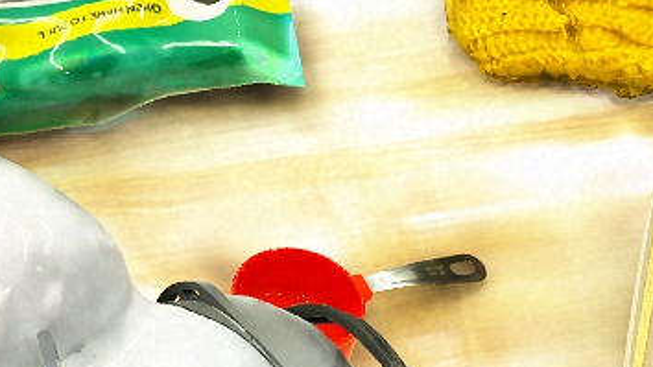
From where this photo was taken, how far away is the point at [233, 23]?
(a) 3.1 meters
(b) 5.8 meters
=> (a)
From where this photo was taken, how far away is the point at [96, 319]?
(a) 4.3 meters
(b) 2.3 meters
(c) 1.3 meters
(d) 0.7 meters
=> (b)
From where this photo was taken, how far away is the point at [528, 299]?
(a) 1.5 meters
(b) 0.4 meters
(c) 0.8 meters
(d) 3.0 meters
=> (d)
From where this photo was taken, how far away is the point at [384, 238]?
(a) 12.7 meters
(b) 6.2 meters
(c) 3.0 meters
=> (c)
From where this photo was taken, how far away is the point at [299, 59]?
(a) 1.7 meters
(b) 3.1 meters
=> (b)
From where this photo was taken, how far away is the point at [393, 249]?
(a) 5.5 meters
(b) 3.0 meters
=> (b)
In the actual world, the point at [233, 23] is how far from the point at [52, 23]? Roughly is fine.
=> 0.1 meters
